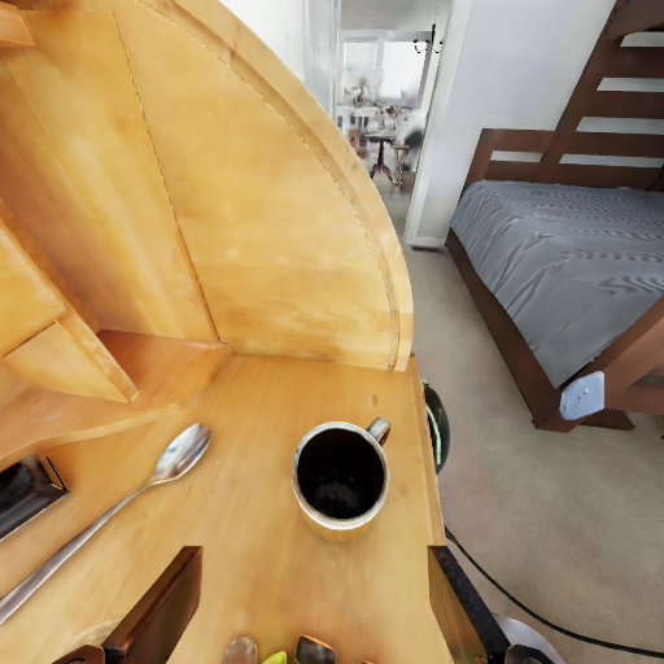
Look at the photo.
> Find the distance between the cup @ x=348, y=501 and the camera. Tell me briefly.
Roughly 24.4cm from the viewpoint.
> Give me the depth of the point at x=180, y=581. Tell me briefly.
It's 8.2cm away.
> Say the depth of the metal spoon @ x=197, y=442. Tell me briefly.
About 28.2cm.
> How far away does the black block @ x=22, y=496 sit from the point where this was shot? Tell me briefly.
Depth: 22.1cm.
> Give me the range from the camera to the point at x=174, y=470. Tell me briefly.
26.4cm or so.
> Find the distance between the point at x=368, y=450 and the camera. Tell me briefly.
The camera is 22.0cm from the point at x=368, y=450.
